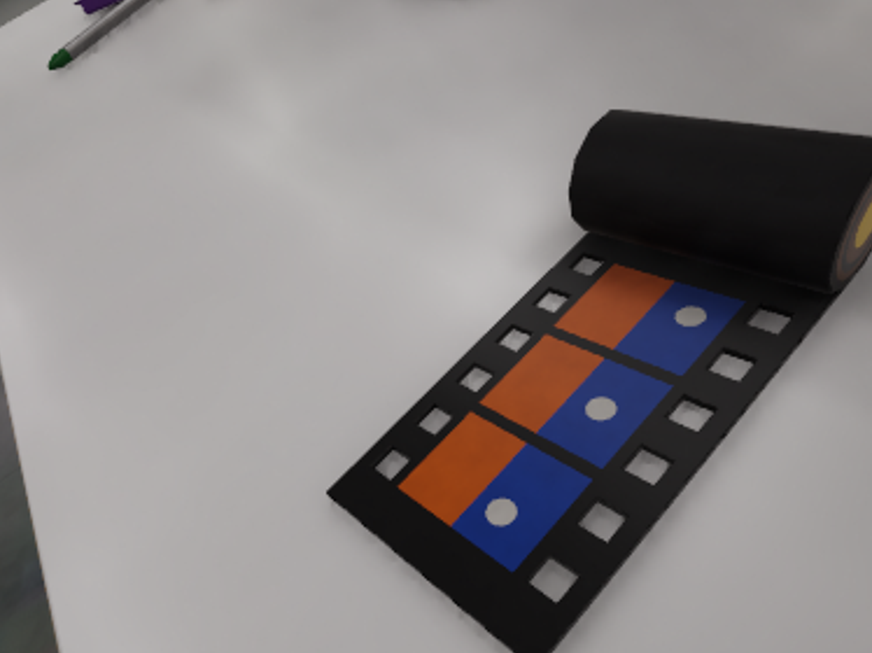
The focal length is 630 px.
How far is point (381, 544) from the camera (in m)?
0.109
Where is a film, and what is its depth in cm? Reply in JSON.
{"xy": [532, 455], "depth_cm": 10.7}
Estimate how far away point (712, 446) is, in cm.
9.7
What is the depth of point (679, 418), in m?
0.105
